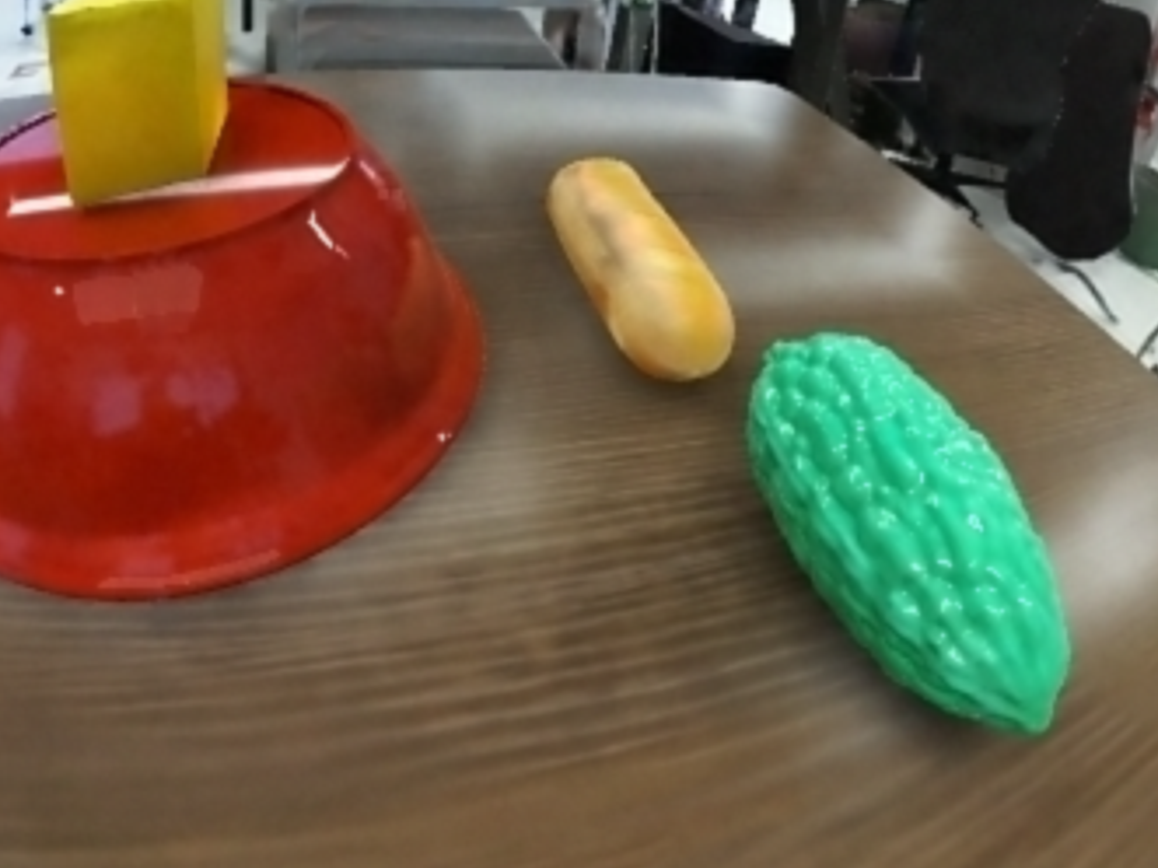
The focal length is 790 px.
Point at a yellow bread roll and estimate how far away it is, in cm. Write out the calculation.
Pixel: (641, 260)
Endpoints: (593, 300), (685, 239)
Apparent span = sqrt((685 - 593)^2 + (300 - 239)^2) = 110 px
Actual span: about 3.0 cm
Depth = focal length * actual span / apparent span = 790 * 3.0 / 110 = 21.5 cm
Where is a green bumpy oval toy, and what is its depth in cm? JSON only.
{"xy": [844, 491], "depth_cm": 13.0}
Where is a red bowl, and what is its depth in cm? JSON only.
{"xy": [176, 435], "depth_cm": 11.6}
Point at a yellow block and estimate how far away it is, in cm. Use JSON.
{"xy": [169, 33], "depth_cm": 11.6}
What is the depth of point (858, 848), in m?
0.106
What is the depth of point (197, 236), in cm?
12.0
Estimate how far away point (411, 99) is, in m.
0.333
